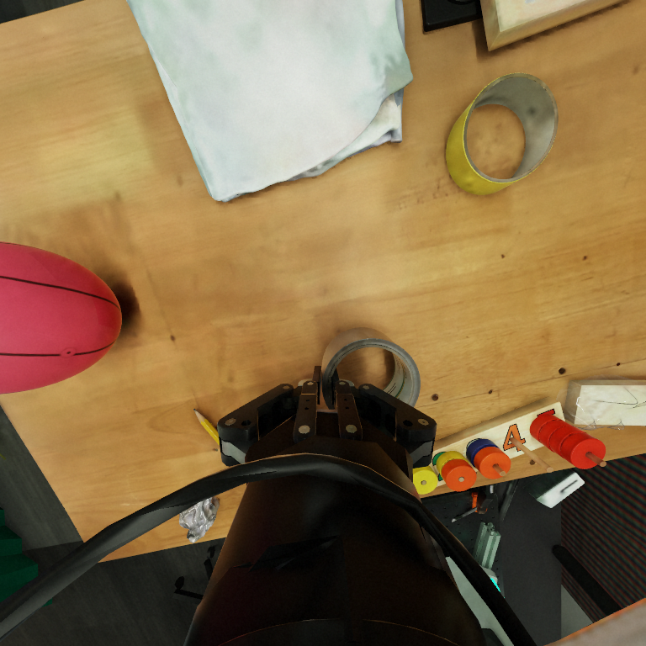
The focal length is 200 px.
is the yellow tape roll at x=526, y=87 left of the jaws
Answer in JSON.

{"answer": false}

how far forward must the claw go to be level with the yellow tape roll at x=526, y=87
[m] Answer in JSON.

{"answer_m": 0.015}

